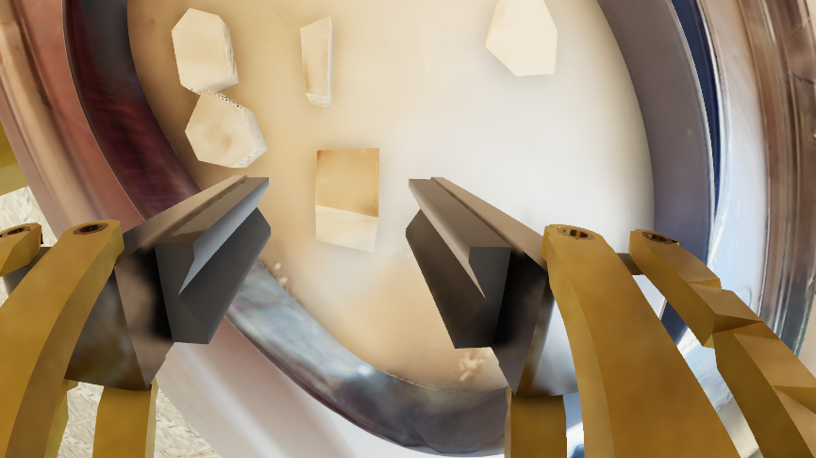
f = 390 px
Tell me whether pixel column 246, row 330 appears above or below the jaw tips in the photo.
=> below
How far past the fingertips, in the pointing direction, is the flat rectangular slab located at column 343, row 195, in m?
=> 0.041
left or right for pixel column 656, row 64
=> right
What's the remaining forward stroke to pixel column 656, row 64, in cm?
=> 3.8
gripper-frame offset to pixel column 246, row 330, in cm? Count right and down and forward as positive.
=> -4.1, 5.8, 1.4
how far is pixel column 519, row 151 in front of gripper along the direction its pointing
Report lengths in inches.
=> 2.3
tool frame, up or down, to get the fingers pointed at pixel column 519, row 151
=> up
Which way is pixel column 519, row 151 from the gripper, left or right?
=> right
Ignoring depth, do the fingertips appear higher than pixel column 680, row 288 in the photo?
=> yes
